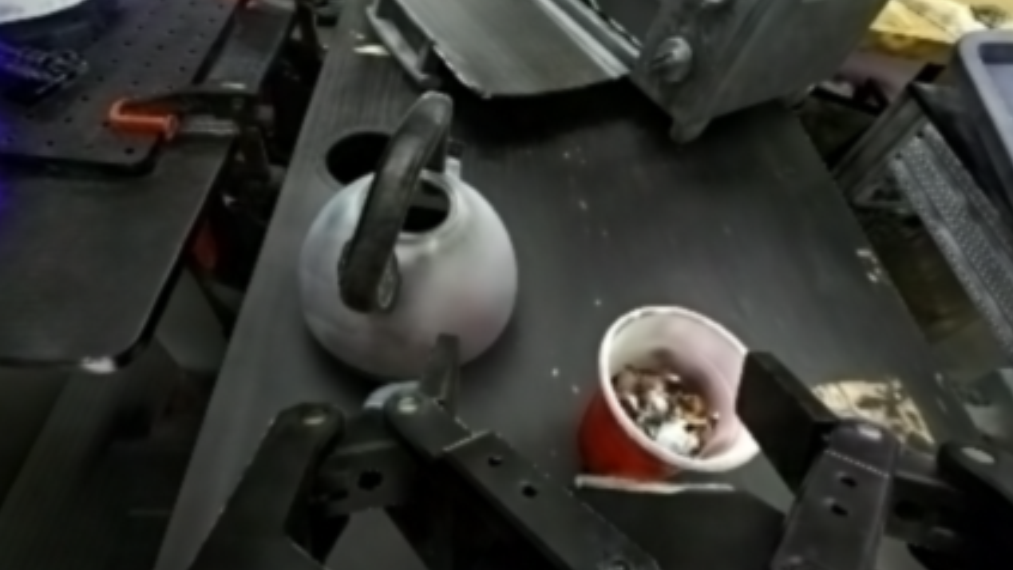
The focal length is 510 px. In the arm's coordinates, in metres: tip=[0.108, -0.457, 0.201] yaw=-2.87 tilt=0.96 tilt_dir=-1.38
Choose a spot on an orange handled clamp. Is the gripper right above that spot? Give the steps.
Orange handled clamp: pixel (223, 101)
Going straight down, the gripper lands at: (516, 479)
Error right in the image ≈ -0.231 m
Error up in the image ≈ 0.228 m
Image right, in the arm's axes = (cos(yaw), sin(yaw)) = (cos(-2.87), sin(-2.87)) = (-0.963, -0.268)
Image up, in the arm's axes = (-sin(yaw), cos(yaw)) = (0.268, -0.963)
Move = error right × image right + error up × image up = -0.231 × (-0.963, -0.268) + 0.228 × (0.268, -0.963) = (0.284, -0.158) m
New position = tip + move = (0.108, -0.457) + (0.284, -0.158) = (0.392, -0.615) m
Distance to move = √(0.284² + (-0.158)²) = 0.325 m
Lined up (within 0.02 m)? 0.325 ≥ 0.02, so no
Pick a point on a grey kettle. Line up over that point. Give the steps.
Grey kettle: pixel (444, 243)
Going straight down, the gripper lands at: (516, 479)
Error right in the image ≈ -0.057 m
Error up in the image ≈ 0.091 m
Image right, in the arm's axes = (cos(yaw), sin(yaw)) = (cos(-2.87), sin(-2.87)) = (-0.963, -0.268)
Image up, in the arm's axes = (-sin(yaw), cos(yaw)) = (0.268, -0.963)
Move = error right × image right + error up × image up = -0.057 × (-0.963, -0.268) + 0.091 × (0.268, -0.963) = (0.079, -0.072) m
New position = tip + move = (0.108, -0.457) + (0.079, -0.072) = (0.187, -0.529) m
Distance to move = √(0.079² + (-0.072)²) = 0.107 m
Lined up before moving (within 0.02 m)? 0.107 ≥ 0.02, so no
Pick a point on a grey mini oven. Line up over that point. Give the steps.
Grey mini oven: pixel (767, 15)
Going straight down, the gripper lands at: (516, 479)
Error right in the image ≈ 0.162 m
Error up in the image ≈ 0.323 m
Image right, in the arm's axes = (cos(yaw), sin(yaw)) = (cos(-2.87), sin(-2.87)) = (-0.963, -0.268)
Image up, in the arm's axes = (-sin(yaw), cos(yaw)) = (0.268, -0.963)
Move = error right × image right + error up × image up = 0.162 × (-0.963, -0.268) + 0.323 × (0.268, -0.963) = (-0.069, -0.354) m
New position = tip + move = (0.108, -0.457) + (-0.069, -0.354) = (0.039, -0.811) m
Distance to move = √((-0.069)² + (-0.354)²) = 0.361 m
Lined up before moving (within 0.02 m)? 0.361 ≥ 0.02, so no
